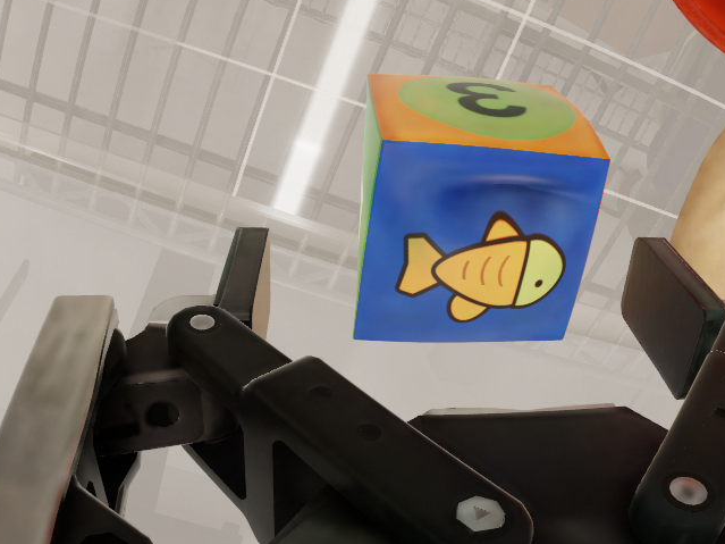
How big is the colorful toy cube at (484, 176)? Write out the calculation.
Real span ≈ 9.6 cm
Edges: (476, 341), (490, 79)
Span in pixels = √((490 − 476)² + (341 − 79)²) = 262 px
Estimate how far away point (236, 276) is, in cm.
12.9
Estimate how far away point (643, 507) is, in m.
0.070
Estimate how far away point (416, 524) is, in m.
0.069
